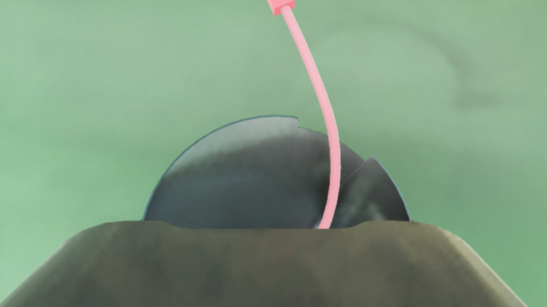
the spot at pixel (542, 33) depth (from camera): 28.3 cm
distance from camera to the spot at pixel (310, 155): 12.8 cm
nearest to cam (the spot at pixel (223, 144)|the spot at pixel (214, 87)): the spot at pixel (223, 144)
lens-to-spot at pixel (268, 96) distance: 27.4 cm
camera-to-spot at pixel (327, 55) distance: 28.0 cm
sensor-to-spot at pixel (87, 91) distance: 27.5 cm
